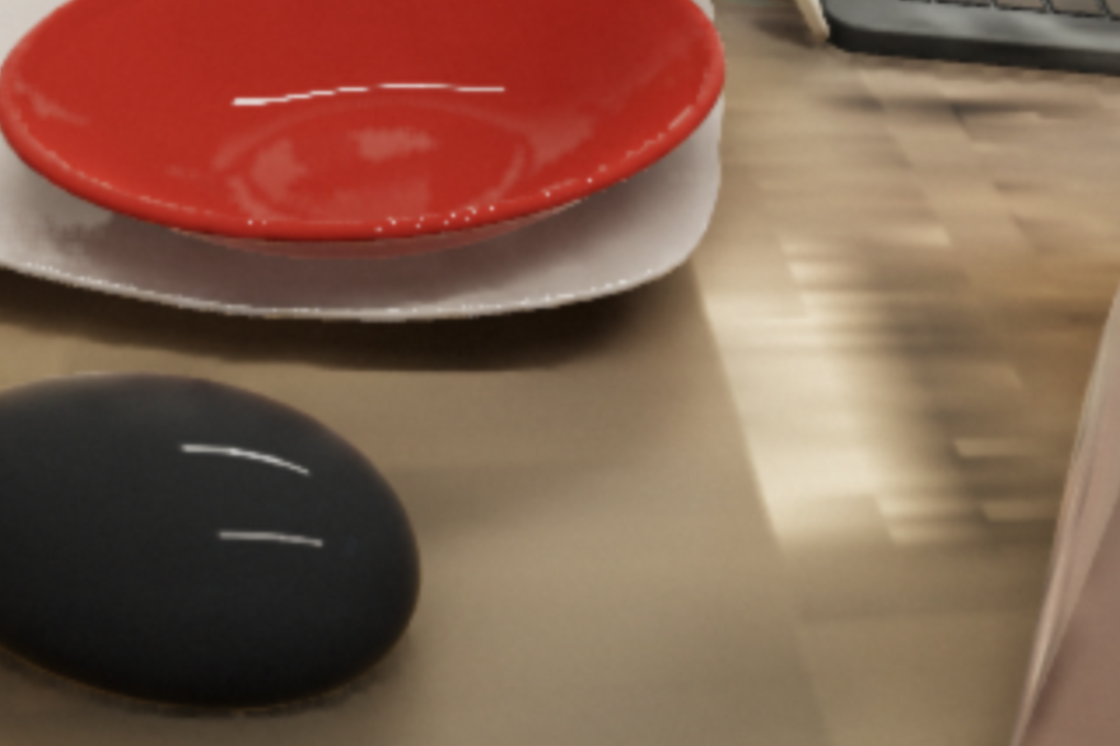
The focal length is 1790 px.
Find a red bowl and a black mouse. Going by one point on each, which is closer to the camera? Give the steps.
Red bowl: pixel (176, 131), depth ~ 43.4 cm
Black mouse: pixel (211, 569), depth ~ 30.1 cm
Depths: 30.1 < 43.4
Answer: black mouse
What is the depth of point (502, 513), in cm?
36.7
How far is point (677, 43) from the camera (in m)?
0.461
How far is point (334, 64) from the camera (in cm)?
47.5
